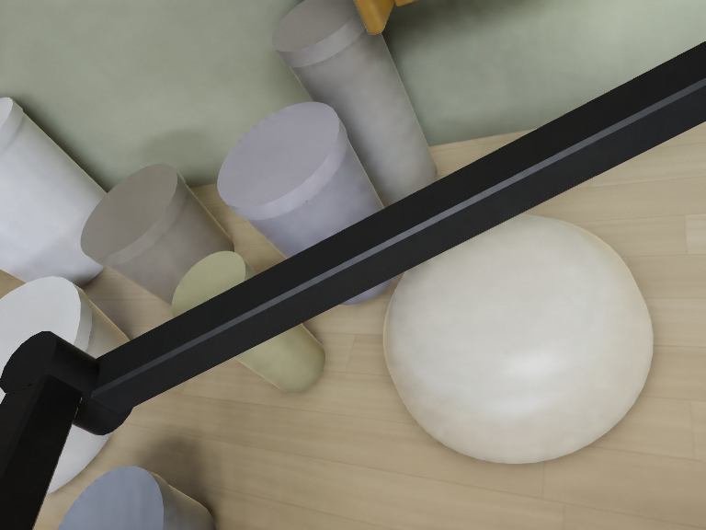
The z-distance from the camera to the upturned pale bowl at column 481, row 377 is 32.0 centimeters.
A string stretched from the point at column 523, row 8 to the tub at column 134, row 245 would measure 39.6 centimeters.
In camera coordinates, the point at column 523, row 8 has a depth of 41.3 centimeters.
